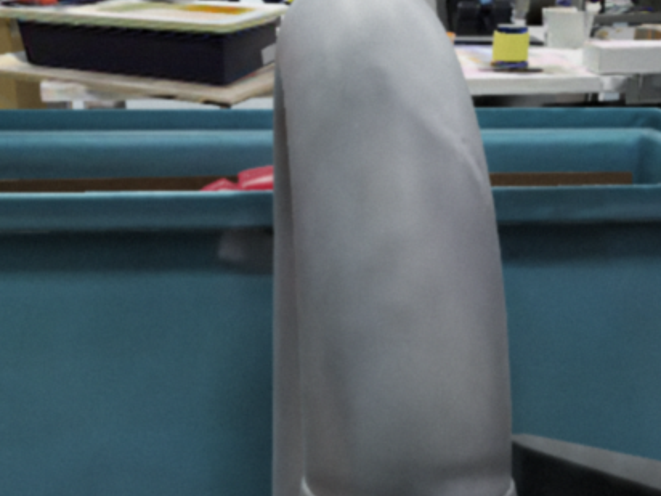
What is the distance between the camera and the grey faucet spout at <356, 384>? 6.9 cm.
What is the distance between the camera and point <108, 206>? 17.4 cm.
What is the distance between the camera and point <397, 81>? 7.7 cm.
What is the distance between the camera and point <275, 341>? 16.0 cm.
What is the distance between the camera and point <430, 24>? 8.6 cm.
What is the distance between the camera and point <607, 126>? 28.6 cm.
